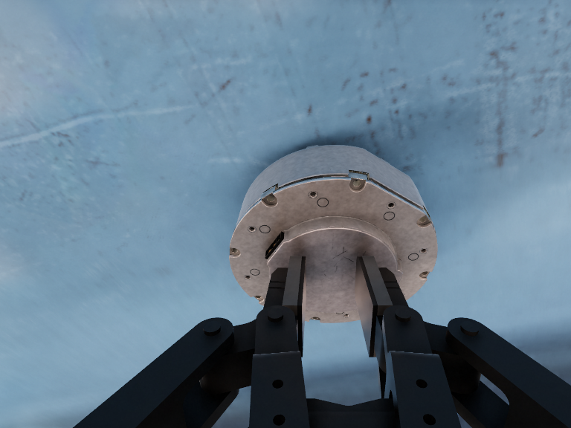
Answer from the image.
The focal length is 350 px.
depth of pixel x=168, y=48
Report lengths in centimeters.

About 14.7 cm

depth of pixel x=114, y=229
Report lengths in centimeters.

About 21.2 cm

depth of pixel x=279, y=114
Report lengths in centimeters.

About 16.1 cm

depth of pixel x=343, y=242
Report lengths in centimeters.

About 14.6 cm

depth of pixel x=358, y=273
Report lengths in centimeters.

About 14.5 cm

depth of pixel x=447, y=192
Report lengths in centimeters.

About 18.2 cm

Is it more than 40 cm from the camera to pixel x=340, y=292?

No

